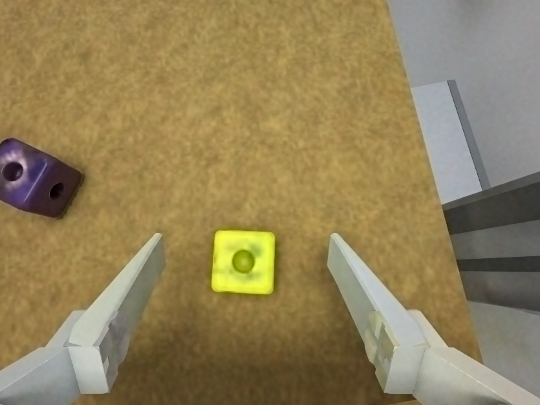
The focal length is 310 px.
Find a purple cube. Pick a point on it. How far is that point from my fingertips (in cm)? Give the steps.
Where the fingertips would meet: pixel (246, 248), depth: about 15.1 cm
Purple cube: pixel (34, 189), depth: about 17.5 cm
Ahead = object depth - fingertip depth = 17.5 - 15.1 = 2.4 cm
Right of the fingertips: about -12.0 cm
Down from the fingertips: about -3.0 cm
Distance = sqrt(ahead^2 + right^2 + down^2) = sqrt(2.4^2 + (-12.0)^2 + (-3.0)^2) = 12.6 cm
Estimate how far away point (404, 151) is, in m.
0.210
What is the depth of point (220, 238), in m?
0.168
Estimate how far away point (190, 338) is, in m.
0.191
